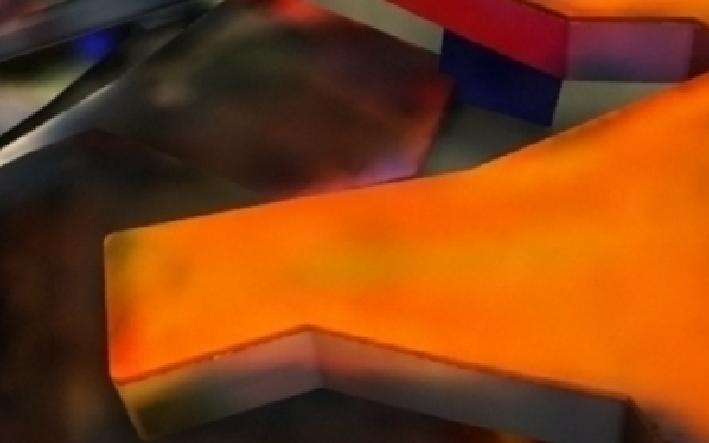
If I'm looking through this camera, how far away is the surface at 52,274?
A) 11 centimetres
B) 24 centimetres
A) 11 centimetres
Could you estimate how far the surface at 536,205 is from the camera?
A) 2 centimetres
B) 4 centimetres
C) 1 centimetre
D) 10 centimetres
D) 10 centimetres
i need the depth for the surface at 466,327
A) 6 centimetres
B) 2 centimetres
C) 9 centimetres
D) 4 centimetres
C) 9 centimetres
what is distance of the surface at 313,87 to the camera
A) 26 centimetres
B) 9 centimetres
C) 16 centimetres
C) 16 centimetres
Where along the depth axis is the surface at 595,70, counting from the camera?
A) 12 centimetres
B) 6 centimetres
A) 12 centimetres
